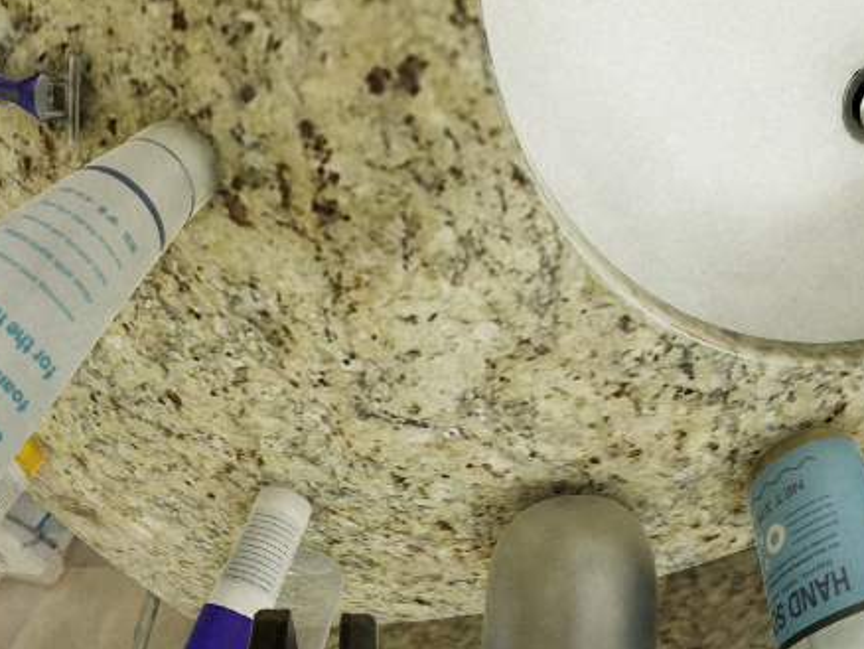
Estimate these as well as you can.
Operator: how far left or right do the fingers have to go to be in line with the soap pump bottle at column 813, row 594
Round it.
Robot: 19 centimeters right
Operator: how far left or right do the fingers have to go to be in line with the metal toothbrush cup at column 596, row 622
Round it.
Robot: 11 centimeters right
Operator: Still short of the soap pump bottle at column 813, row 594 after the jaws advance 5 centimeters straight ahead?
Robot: no
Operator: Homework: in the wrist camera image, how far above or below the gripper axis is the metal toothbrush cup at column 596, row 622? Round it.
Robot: 10 centimeters down
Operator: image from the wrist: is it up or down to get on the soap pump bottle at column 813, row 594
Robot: down
